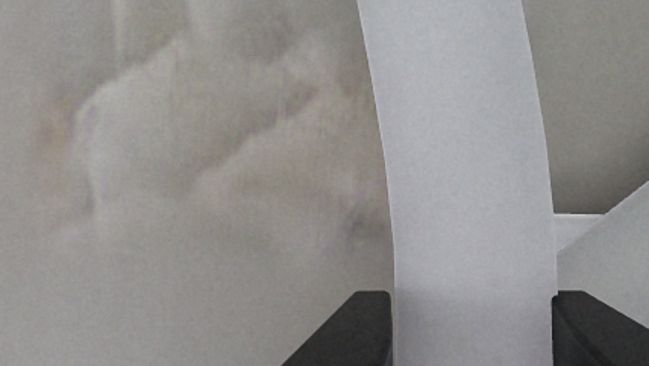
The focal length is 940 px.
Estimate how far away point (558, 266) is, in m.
0.15
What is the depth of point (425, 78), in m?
0.11
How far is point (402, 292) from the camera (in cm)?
10.7
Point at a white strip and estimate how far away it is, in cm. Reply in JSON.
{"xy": [481, 265], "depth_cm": 10.5}
